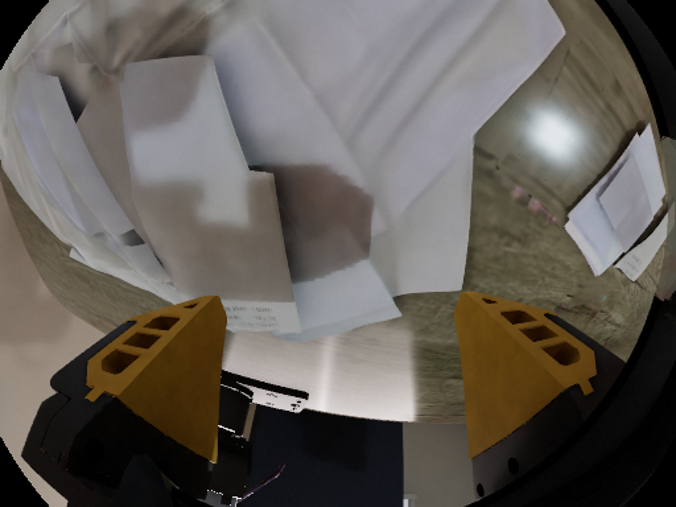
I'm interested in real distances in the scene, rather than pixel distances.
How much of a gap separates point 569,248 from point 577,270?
31mm

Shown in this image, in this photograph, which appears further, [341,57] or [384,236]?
[384,236]

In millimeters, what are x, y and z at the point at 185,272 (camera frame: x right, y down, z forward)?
(-79, 10, 121)

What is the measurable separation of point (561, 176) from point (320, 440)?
86.2 centimetres

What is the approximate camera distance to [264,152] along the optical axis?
0.299 ft

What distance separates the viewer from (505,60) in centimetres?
7.2

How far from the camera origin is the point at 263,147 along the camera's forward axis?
90mm

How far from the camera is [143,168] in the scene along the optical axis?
84 millimetres

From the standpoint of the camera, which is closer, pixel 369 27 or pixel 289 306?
pixel 369 27

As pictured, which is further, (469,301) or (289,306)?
(289,306)

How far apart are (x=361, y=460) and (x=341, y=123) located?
898 mm

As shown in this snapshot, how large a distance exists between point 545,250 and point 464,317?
10.1 cm

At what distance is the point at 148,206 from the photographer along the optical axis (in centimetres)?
9.6

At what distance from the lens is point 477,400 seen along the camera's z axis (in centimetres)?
7.2

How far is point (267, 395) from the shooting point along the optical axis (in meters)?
0.288

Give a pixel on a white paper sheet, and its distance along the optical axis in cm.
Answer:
(186, 210), 9.6 cm

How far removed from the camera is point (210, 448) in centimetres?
6.7

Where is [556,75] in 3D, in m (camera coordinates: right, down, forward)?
(0.102, -0.083, 0.073)
